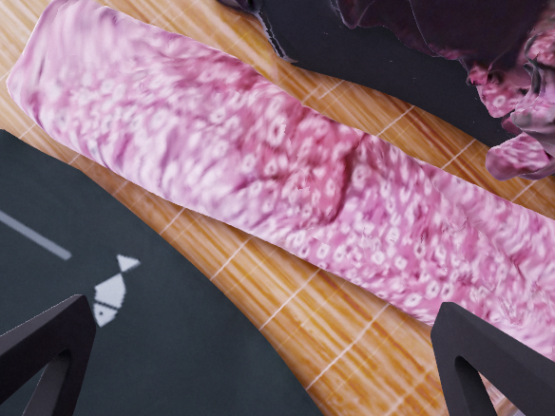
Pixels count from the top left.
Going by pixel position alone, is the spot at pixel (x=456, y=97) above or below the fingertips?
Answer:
Above.
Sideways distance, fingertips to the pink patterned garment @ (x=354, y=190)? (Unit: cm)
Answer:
6.9 centimetres right.
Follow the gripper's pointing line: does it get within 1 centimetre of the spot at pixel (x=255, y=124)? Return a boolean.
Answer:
False
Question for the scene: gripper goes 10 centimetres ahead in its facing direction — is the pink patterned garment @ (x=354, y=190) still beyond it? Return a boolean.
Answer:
True
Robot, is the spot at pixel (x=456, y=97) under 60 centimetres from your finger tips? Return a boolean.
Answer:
True
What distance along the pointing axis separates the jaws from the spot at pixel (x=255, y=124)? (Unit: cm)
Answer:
About 23.9 centimetres.
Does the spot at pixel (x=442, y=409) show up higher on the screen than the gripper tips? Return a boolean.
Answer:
False.
